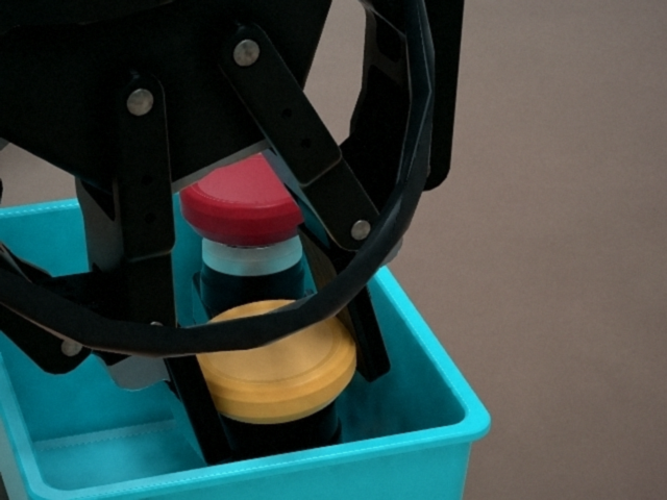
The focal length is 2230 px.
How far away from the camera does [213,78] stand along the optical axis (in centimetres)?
47.6

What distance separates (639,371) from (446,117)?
203mm

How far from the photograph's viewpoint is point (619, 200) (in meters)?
0.784

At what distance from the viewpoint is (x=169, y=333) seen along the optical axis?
0.343m

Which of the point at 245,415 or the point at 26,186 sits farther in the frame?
the point at 26,186

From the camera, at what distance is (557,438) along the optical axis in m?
0.649

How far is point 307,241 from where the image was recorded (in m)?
0.523

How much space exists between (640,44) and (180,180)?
1.505 feet

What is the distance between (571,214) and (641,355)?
97 mm

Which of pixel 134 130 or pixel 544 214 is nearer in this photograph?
pixel 134 130

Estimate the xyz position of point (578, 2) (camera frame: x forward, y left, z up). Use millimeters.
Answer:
(949, -105, 106)

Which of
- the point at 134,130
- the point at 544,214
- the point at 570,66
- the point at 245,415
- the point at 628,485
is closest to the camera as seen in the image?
the point at 134,130

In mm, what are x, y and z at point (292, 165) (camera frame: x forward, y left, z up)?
(486, 9, 19)

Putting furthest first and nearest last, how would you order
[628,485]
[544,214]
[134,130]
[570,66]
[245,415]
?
[570,66]
[544,214]
[628,485]
[245,415]
[134,130]

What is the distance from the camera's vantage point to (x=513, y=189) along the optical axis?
0.792 metres

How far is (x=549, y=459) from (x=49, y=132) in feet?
0.749

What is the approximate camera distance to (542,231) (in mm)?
763

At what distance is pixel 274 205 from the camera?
58.4cm

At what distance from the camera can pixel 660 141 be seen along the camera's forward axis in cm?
82.7

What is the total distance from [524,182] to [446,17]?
1.013ft

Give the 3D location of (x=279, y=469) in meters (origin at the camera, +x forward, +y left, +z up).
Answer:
(0.502, 0.012, -0.049)

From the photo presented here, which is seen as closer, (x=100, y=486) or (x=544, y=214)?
(x=100, y=486)

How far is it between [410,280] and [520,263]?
1.55 inches
